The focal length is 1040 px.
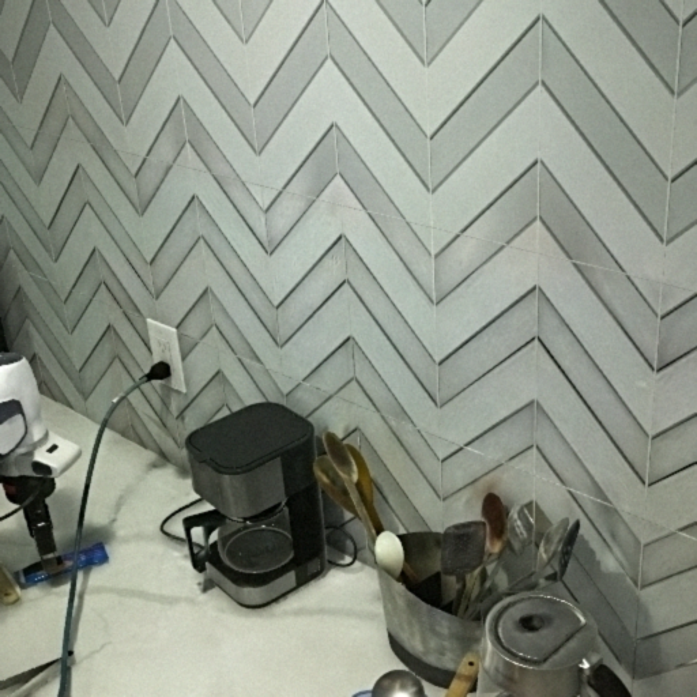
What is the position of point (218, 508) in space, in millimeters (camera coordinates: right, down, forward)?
(-185, 227, 1482)

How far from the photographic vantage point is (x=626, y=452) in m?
1.19

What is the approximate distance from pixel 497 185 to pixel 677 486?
0.39 metres

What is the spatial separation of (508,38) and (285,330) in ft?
1.96

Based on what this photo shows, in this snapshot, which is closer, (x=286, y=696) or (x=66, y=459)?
(x=286, y=696)

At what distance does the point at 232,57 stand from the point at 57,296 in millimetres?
766

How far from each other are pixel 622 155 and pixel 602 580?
1.775 feet

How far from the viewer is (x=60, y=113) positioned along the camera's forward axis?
171.4 centimetres

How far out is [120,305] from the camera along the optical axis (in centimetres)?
182.4

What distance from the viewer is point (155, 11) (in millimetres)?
1446

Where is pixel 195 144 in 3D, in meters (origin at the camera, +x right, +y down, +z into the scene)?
(-0.221, -0.293, 1.503)

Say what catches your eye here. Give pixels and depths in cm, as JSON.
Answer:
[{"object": "dark grey utensil", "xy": [470, 557], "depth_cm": 134.4}, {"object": "black coffee maker", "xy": [270, 467], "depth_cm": 145.8}, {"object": "dark wooden spoon", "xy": [494, 503], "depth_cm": 133.8}]

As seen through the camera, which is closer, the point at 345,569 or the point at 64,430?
the point at 345,569

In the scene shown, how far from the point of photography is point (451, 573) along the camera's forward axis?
1348mm

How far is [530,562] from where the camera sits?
136.6 centimetres

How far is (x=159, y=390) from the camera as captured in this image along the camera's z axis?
1.84 metres

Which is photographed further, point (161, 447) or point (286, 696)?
point (161, 447)

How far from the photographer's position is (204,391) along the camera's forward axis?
1745 millimetres
